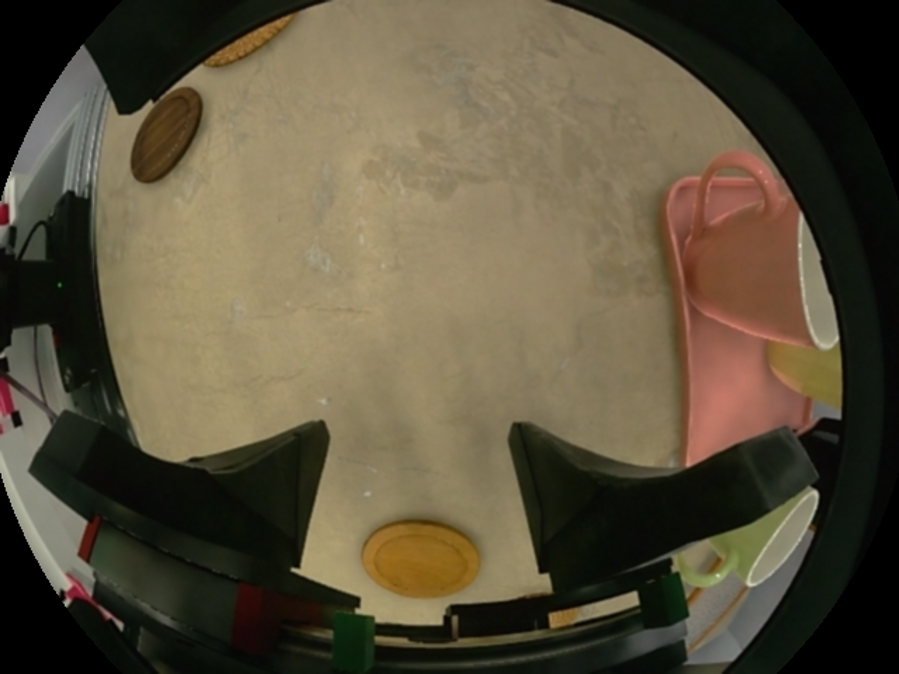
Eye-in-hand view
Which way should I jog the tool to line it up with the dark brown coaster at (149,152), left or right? Left.
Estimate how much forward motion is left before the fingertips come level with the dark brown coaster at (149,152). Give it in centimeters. ~14.1 centimeters.
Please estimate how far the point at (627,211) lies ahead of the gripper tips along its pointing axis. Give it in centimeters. ~10.1 centimeters.
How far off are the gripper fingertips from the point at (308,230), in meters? ~0.128 meters.
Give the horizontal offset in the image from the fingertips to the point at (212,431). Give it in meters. 0.165 meters left.
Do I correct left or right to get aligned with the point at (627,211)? Right.
